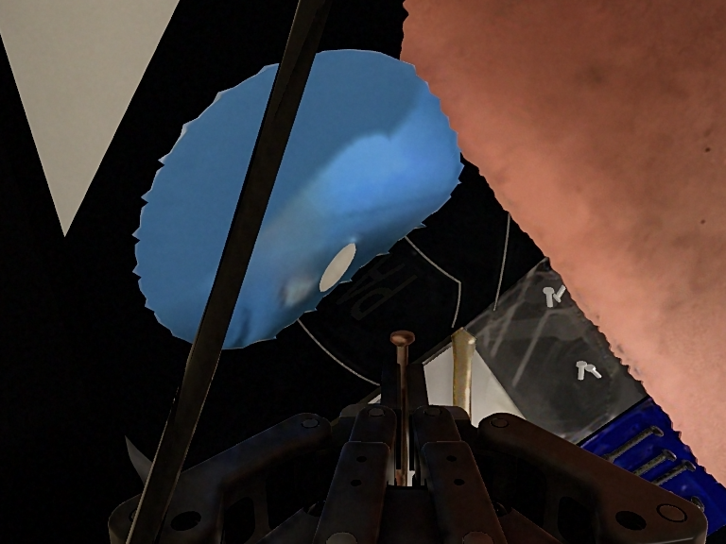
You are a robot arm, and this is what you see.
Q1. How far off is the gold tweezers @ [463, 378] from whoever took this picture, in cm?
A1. Approximately 20.4 centimeters.

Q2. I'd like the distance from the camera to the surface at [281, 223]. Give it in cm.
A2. Approximately 18.4 centimeters.

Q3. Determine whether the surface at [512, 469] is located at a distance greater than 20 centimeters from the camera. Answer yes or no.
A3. No.

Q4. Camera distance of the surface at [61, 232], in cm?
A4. Approximately 20.9 centimeters.

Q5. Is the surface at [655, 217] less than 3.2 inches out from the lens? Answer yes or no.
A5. No.

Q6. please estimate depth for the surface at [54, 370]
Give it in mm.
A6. Approximately 220 millimeters.

